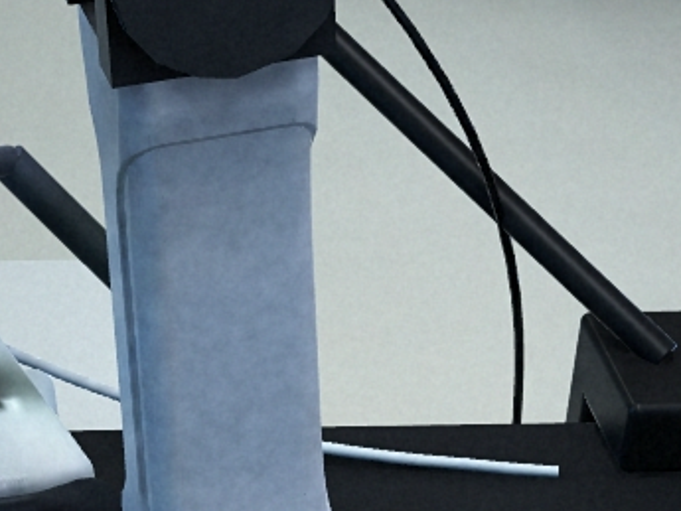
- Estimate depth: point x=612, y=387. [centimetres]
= 134
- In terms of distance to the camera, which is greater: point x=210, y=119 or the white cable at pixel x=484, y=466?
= white cable at pixel x=484, y=466
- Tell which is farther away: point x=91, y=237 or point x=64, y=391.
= point x=64, y=391
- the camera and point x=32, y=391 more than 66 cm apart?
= yep
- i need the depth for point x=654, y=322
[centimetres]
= 138
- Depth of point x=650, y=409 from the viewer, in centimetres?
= 132
